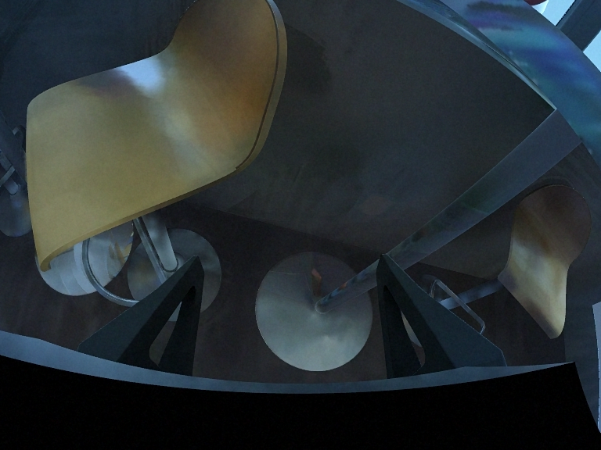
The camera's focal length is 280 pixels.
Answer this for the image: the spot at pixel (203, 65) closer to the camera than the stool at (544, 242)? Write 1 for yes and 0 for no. 1
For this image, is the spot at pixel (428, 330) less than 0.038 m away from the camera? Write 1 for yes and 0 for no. 0
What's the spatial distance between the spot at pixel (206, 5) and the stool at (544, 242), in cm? About 114.4 cm, straight-line.
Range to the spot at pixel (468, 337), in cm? I'd say 7.2 cm.
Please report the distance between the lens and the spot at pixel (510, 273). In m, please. Estimated at 0.615 m.
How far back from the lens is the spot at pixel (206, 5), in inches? The camera is 14.4 in from the spot at pixel (206, 5).
